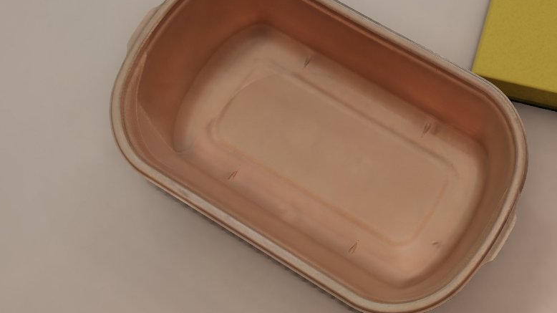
The object referred to as the brown paper lunch box is roughly 19.4 cm long.
Width-wise, the brown paper lunch box comes in at 11.3 cm.
